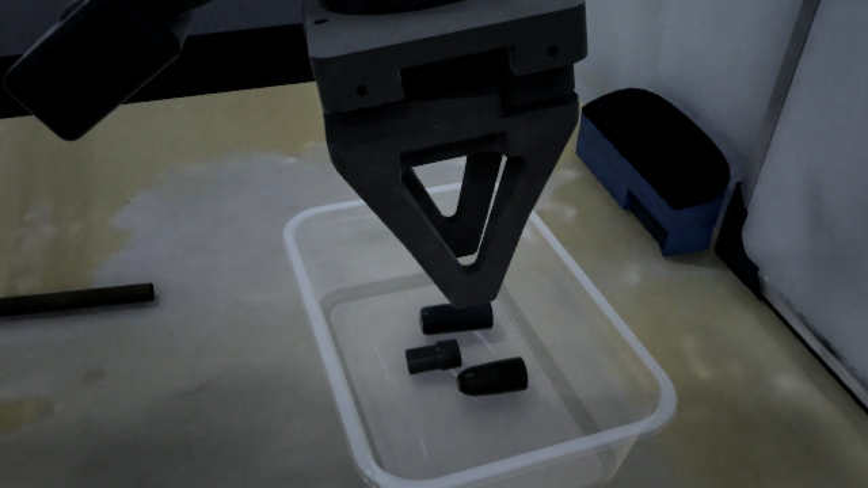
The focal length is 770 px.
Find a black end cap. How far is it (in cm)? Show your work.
Location: (417, 362)
Endpoints: (407, 361), (460, 352)
Size in the image = √((460 - 407)² + (361 - 352)²) = 54 px
Physical size ≈ 2.4 cm
Distance = focal length × physical size / size in the image = 770 × 2.4 / 54 = 34.2 cm
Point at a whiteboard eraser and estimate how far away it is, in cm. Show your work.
Location: (621, 124)
Endpoints: (617, 201), (700, 130)
Size in the image = √((700 - 617)² + (201 - 130)²) = 109 px
Physical size ≈ 6.2 cm
Distance = focal length × physical size / size in the image = 770 × 6.2 / 109 = 43.8 cm
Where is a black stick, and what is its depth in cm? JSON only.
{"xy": [71, 300], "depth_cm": 37.4}
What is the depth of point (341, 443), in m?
0.315
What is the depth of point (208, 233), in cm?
43.4
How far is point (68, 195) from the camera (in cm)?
46.3
